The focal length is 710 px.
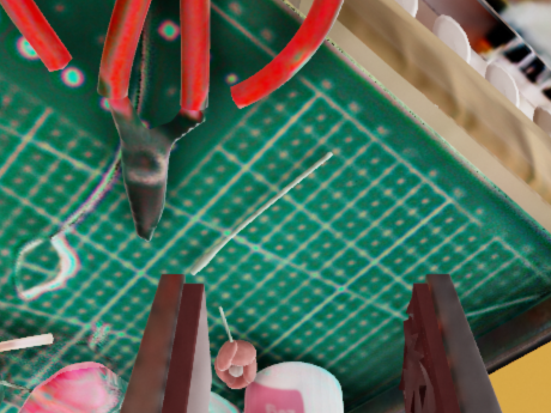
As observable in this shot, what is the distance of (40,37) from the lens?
0.528 ft

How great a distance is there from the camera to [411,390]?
0.346 ft

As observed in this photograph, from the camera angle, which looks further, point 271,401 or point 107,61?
point 271,401

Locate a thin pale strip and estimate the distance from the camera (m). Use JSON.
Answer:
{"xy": [17, 342], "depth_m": 0.225}

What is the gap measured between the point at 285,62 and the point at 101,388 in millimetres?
119

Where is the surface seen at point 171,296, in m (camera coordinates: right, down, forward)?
(-0.015, 0.013, 0.103)

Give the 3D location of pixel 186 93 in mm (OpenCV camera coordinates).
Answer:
(-22, -28, 176)

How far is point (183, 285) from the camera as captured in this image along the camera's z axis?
0.348 feet

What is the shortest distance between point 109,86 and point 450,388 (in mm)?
115

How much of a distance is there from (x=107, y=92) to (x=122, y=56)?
0.034 feet

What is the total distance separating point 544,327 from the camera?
0.214m

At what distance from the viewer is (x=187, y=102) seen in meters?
0.176

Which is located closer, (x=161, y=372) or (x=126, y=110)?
(x=161, y=372)

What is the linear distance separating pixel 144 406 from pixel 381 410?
168mm

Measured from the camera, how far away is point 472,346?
95mm

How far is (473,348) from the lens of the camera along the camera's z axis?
9.4cm

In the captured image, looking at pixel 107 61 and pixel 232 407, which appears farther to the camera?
pixel 232 407

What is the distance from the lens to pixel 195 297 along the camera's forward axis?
10.4 centimetres

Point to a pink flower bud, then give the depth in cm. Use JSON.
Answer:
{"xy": [237, 365], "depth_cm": 22.7}
